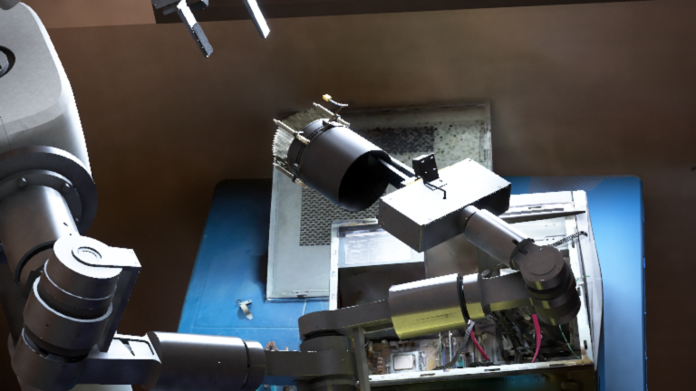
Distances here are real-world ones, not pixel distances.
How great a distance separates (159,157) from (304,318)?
0.897 meters

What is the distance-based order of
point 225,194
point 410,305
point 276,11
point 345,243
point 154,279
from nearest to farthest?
point 410,305
point 345,243
point 276,11
point 225,194
point 154,279

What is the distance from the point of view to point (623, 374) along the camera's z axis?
279.0 centimetres

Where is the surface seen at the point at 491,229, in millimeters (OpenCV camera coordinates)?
(185, 44, 2394)

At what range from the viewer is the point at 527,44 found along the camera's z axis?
9.961 feet

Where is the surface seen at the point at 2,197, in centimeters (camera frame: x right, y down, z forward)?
(-43.1, 0.3, 231.2)

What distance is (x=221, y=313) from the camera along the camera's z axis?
2.997m

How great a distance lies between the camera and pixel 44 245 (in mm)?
2234

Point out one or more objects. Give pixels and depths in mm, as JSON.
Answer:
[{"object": "black cylinder", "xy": [339, 157], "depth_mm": 2491}]

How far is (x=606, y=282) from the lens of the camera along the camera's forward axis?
2.947 meters

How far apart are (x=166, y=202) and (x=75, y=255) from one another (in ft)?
3.873

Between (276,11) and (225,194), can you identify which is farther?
(225,194)

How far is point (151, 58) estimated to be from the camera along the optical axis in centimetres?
312.1

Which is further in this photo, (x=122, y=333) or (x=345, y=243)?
(x=122, y=333)

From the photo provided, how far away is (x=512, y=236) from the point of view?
2.376m

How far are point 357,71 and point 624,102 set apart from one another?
449 millimetres

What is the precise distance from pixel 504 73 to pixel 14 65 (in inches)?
37.72

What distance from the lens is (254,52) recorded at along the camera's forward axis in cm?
309.5
